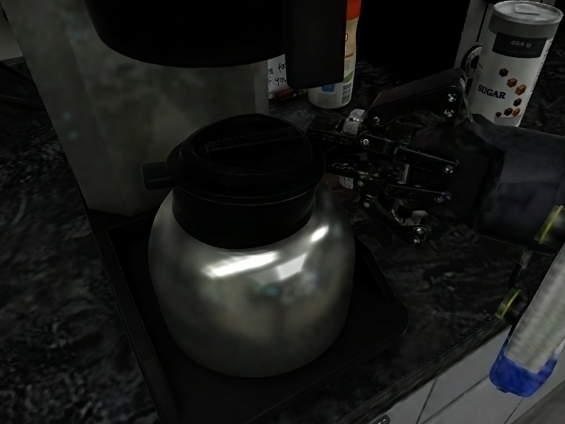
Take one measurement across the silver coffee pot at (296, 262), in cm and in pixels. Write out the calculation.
True size ≈ 15.2 cm
Edge pixels: (148, 264), (355, 247)
Apparent size = sqrt((355 - 148)^2 + (264 - 247)^2) = 208 px
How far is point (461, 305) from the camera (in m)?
0.41
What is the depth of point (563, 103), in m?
0.72
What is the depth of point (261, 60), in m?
0.22
